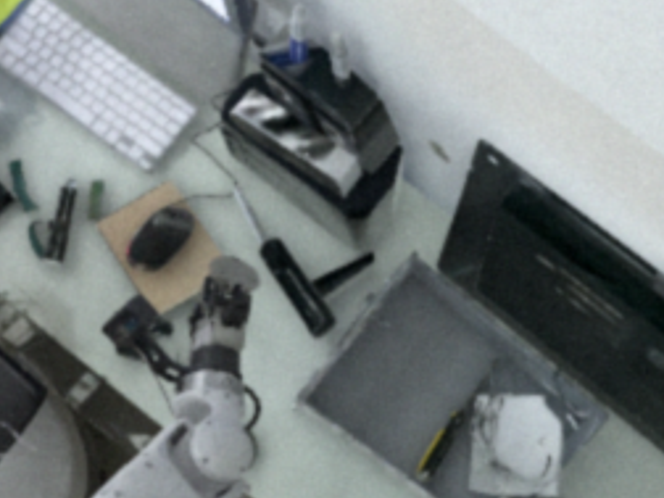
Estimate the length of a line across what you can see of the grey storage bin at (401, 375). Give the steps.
True size ~ 23.5 cm
Opposite edges: (390, 476), (510, 334)
Size in pixels = sqrt((510 - 390)**2 + (476 - 334)**2) = 186 px
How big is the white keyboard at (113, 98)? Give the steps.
True size ~ 28.4 cm
Opposite edges: (11, 24), (174, 142)
Size in pixels = sqrt((174 - 11)**2 + (142 - 24)**2) = 201 px
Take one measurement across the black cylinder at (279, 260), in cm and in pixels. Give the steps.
True size ~ 23.3 cm
Opposite edges: (234, 190), (328, 334)
Size in pixels = sqrt((328 - 234)**2 + (334 - 190)**2) = 172 px
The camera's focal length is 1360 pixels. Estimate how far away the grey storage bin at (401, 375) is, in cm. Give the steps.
Depth = focal length * true size / size in pixels = 1360 * 23.5 / 186 = 171.8 cm
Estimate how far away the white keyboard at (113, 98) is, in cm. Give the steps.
Depth = focal length * true size / size in pixels = 1360 * 28.4 / 201 = 192.2 cm
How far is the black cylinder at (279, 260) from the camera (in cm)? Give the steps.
Depth = focal length * true size / size in pixels = 1360 * 23.3 / 172 = 184.2 cm
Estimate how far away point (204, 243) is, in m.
1.82
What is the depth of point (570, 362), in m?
1.73
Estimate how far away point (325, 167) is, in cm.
167.1
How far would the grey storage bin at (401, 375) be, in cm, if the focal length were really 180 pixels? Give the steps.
Depth = focal length * true size / size in pixels = 180 * 23.5 / 186 = 22.7 cm
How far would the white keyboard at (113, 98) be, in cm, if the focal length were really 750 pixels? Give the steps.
Depth = focal length * true size / size in pixels = 750 * 28.4 / 201 = 106.0 cm
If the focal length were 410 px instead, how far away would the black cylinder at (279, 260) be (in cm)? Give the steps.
Depth = focal length * true size / size in pixels = 410 * 23.3 / 172 = 55.5 cm
